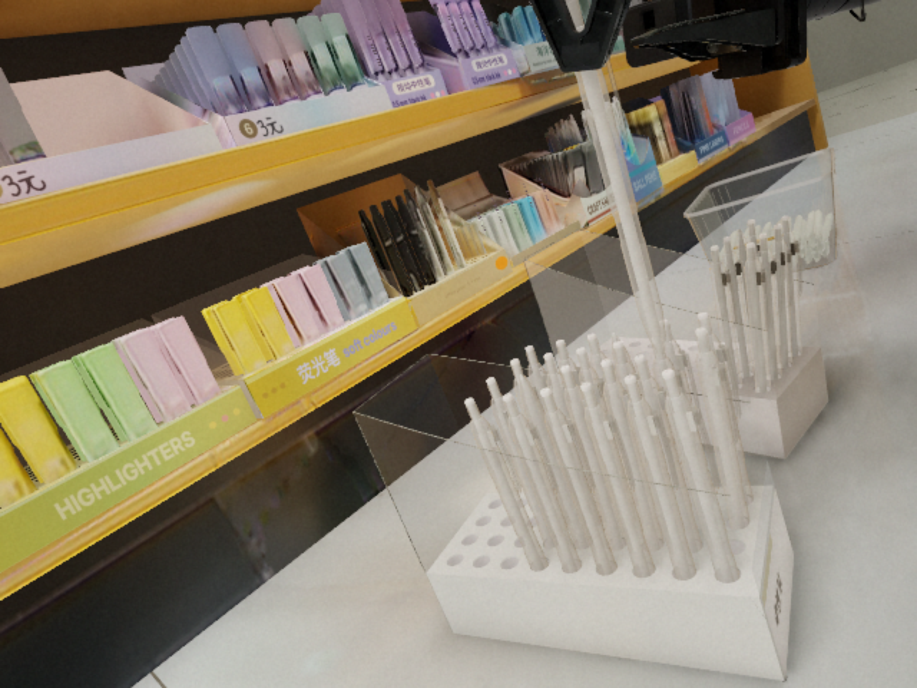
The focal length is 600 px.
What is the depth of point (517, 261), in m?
0.70
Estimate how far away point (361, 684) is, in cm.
32.9
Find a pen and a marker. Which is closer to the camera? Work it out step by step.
Pen: at (649, 311), depth ≈ 23.0 cm
Marker: at (32, 432), depth ≈ 37.0 cm
Depths: 23.0 < 37.0
Closer to the camera: pen
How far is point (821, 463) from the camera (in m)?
0.36
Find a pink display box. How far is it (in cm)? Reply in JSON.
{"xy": [47, 123], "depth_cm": 51.9}
